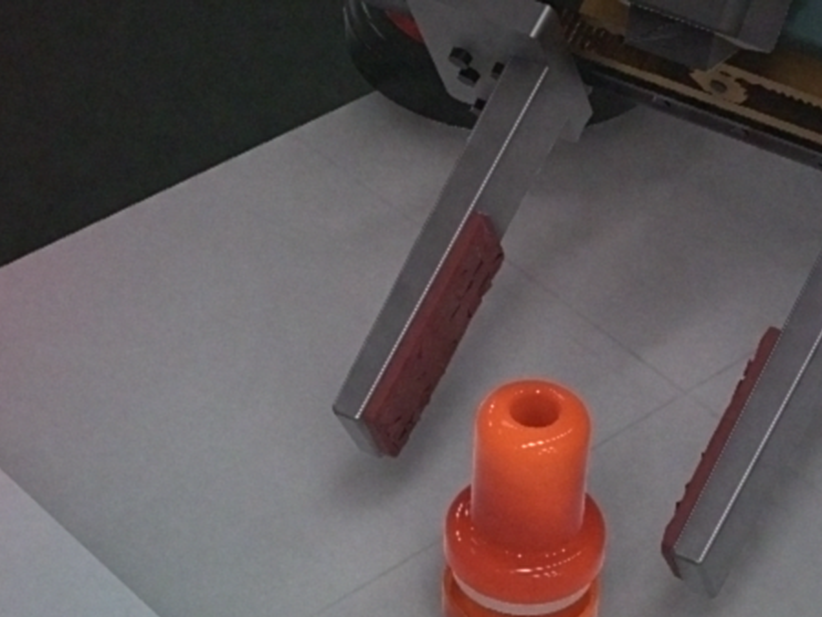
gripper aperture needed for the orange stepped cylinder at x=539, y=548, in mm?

22

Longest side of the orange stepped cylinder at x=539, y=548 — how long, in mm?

38

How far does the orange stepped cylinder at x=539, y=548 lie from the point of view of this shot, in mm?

427

